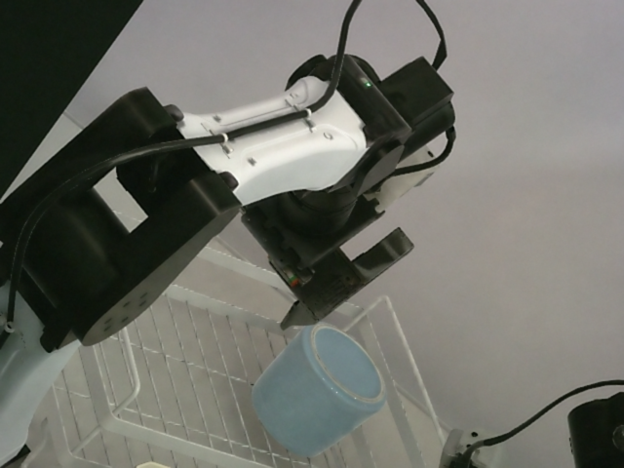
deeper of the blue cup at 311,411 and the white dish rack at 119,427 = blue cup
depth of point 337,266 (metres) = 1.47
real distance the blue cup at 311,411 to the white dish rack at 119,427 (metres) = 0.28
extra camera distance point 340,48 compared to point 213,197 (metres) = 0.18
